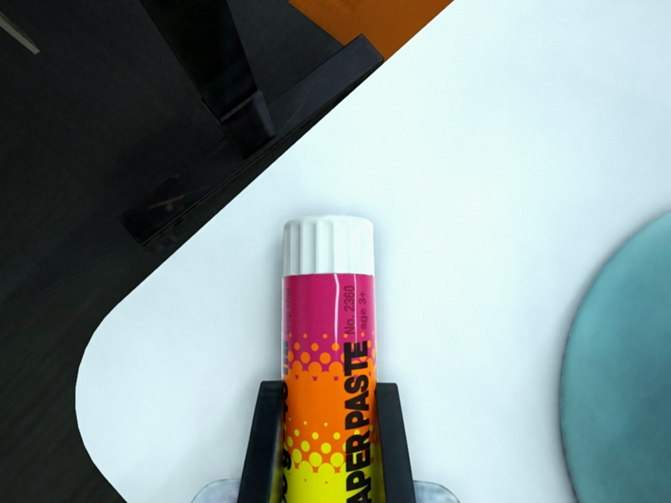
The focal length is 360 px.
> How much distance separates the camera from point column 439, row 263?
about 13cm
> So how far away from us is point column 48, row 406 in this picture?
about 72cm
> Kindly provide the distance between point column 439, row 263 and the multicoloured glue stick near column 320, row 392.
about 6cm
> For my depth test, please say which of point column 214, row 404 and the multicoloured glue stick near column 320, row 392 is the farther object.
point column 214, row 404
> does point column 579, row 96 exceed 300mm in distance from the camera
no
